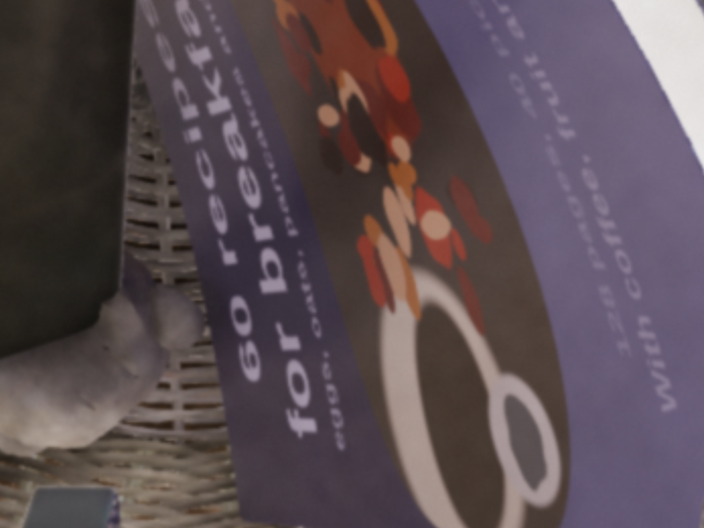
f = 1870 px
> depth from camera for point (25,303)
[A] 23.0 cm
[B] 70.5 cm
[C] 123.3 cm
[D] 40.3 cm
D
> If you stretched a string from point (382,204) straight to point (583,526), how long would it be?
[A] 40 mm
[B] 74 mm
B
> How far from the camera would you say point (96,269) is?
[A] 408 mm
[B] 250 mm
A
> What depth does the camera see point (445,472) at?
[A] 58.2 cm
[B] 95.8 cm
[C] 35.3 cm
C
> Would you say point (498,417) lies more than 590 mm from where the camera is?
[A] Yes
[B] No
B
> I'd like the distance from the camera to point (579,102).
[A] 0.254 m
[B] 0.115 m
A
